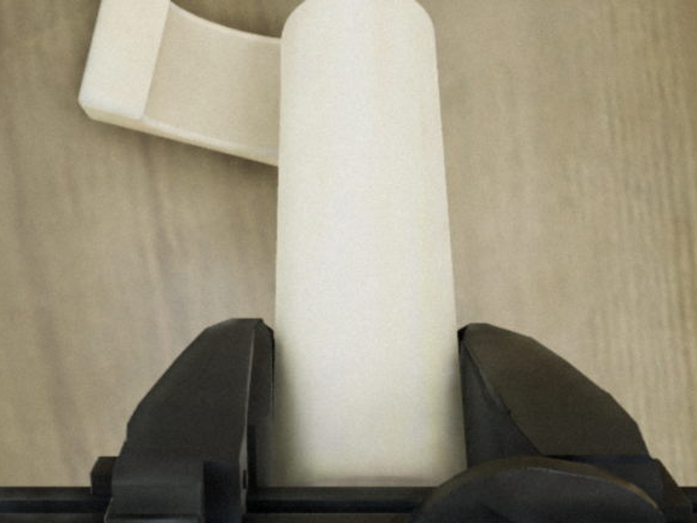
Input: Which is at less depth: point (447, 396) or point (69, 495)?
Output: Point (447, 396) and point (69, 495) differ in depth, and the closer of them is point (69, 495).
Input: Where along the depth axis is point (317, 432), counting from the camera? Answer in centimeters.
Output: The distance from the camera to point (317, 432) is 13.1 centimeters.
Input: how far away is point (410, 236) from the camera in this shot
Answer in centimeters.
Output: Along the camera's viewing axis, point (410, 236) is 14.5 centimeters out.
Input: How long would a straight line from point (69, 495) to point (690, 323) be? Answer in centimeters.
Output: Point (69, 495) and point (690, 323) sit about 20.4 centimeters from each other.
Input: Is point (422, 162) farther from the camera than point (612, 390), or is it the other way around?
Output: Comparing point (612, 390) and point (422, 162), the more distant object is point (612, 390).
